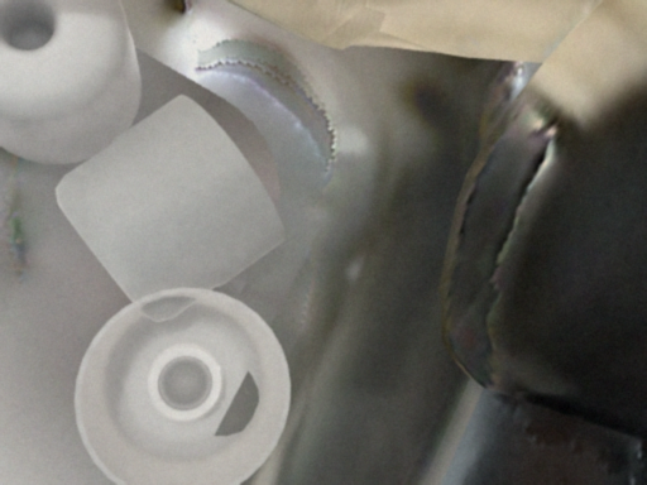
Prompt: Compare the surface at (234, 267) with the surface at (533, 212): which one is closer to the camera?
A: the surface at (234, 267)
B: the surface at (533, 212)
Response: B: the surface at (533, 212)

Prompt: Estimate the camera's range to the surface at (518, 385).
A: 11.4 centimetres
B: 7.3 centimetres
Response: A: 11.4 centimetres

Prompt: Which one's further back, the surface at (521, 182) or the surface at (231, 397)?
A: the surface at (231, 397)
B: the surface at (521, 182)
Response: A: the surface at (231, 397)

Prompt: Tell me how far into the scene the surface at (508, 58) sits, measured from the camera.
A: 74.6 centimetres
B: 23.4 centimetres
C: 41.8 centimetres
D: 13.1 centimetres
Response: D: 13.1 centimetres

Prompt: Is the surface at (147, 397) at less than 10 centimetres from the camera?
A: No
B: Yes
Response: A: No

